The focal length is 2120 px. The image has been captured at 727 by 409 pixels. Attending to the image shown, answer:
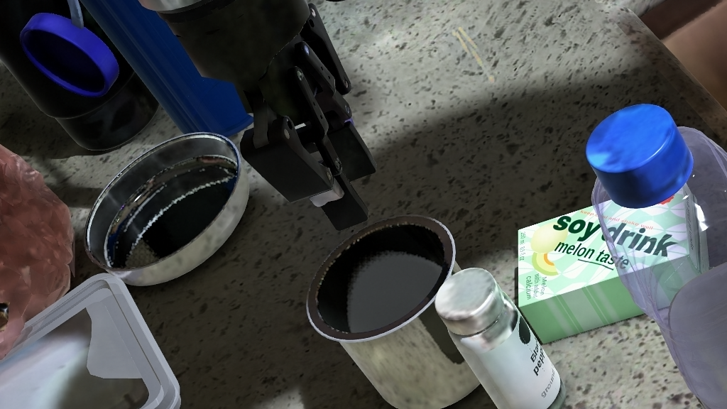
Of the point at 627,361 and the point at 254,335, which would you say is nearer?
the point at 627,361

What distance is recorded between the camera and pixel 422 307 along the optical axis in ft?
4.05

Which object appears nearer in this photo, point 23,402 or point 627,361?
point 627,361

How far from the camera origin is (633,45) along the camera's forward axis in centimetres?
144.2

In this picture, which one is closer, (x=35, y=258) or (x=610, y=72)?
(x=610, y=72)

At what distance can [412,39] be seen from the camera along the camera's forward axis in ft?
5.15

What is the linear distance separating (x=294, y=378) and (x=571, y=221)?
0.710 feet

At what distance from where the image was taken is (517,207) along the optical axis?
1.39 meters

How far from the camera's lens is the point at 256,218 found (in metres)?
1.51

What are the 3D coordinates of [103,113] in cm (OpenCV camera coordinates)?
(-20.0, -7.0, 162.9)

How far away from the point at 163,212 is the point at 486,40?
0.27m

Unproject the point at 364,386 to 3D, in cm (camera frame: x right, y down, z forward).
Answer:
(0.1, 11.5, 133.8)

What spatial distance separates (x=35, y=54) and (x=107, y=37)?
0.406ft

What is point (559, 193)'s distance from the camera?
1375 mm

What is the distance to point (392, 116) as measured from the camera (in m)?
1.52

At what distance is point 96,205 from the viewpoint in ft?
5.14

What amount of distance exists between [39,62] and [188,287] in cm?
19.0
